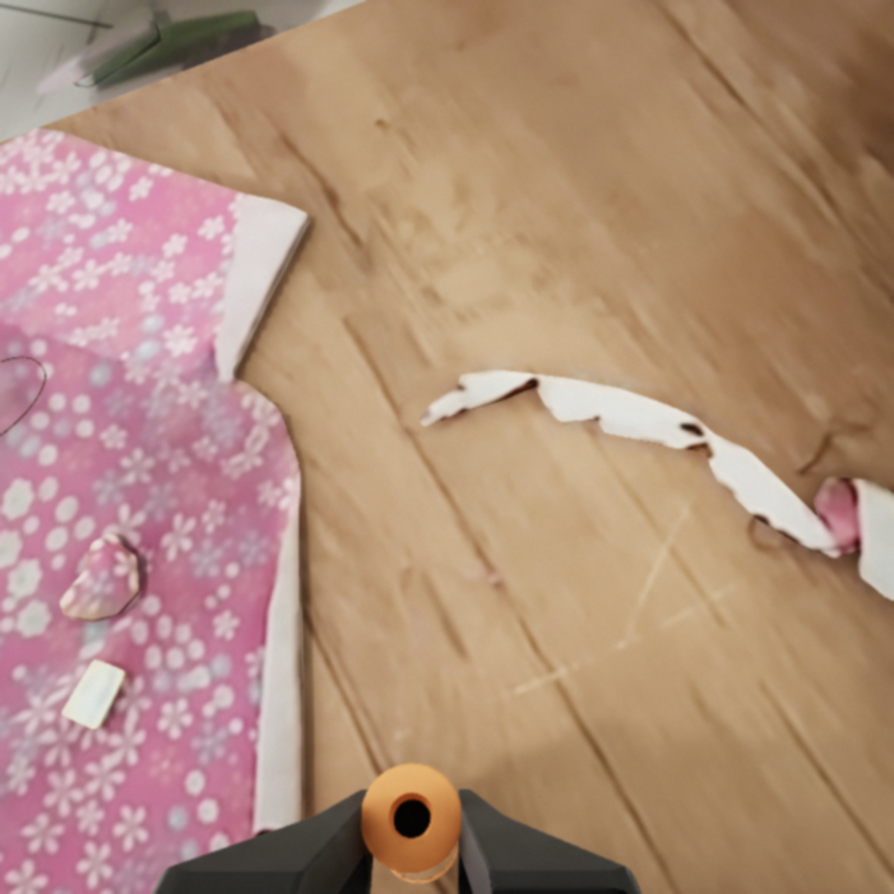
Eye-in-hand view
Measured along the approach axis, the fingertips are short of the small pink fabric scrap located at x=98, y=581 by 6.1 centimetres.
Pointing the fingers straight at the small pink fabric scrap located at x=98, y=581 calls for a shift of 8.9 centimetres to the left and 3.3 centimetres up.
In the photo, the long white fabric scrap located at x=837, y=530 is found to the right of the gripper.
The axial distance from the jaws to the small white rectangle located at x=90, y=704 is 4.5 centimetres.
Centering the tool tip on the small white rectangle located at x=90, y=704 calls for a sideways translation of 8.6 centimetres to the left.
In the wrist camera image, pointing straight at the long white fabric scrap located at x=837, y=530 requires the gripper to move up.
